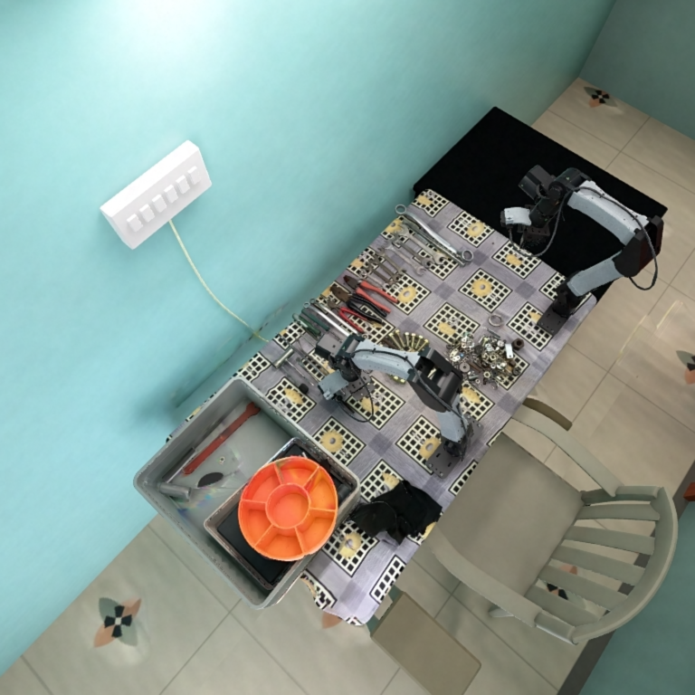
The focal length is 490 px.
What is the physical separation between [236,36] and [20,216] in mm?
452

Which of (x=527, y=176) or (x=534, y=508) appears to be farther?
(x=534, y=508)

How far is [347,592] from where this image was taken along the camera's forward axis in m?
1.27

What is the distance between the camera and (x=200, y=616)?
6.065ft

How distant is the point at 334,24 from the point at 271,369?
91.2 centimetres

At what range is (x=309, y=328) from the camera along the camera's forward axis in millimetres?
1548

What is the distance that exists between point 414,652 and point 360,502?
49.4cm

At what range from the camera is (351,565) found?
1.29 meters

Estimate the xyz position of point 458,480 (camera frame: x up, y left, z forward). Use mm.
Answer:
(-379, -315, 1389)

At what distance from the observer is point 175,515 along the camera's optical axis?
1241 millimetres

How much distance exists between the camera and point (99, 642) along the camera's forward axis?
1814 millimetres

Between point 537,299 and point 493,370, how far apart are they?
1.003 feet

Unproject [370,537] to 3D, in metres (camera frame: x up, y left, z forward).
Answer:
(-0.494, -0.060, 1.275)

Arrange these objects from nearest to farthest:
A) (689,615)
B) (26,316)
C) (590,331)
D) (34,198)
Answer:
(34,198) → (26,316) → (689,615) → (590,331)

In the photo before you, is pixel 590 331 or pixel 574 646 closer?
pixel 574 646

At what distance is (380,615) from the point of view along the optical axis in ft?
6.08

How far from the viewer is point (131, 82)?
72.4 cm
